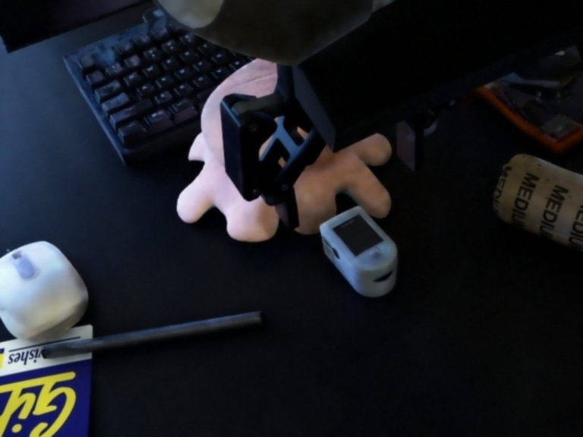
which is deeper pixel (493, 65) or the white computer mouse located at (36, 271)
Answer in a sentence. The white computer mouse located at (36, 271) sits farther back.
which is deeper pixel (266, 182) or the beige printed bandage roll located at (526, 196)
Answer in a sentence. The beige printed bandage roll located at (526, 196) sits farther back.
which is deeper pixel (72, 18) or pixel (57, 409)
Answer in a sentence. Pixel (72, 18) sits farther back.
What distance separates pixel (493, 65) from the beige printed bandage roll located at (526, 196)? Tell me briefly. Roughly 23.3cm.
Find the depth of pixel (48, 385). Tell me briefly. 50.8cm, roughly.
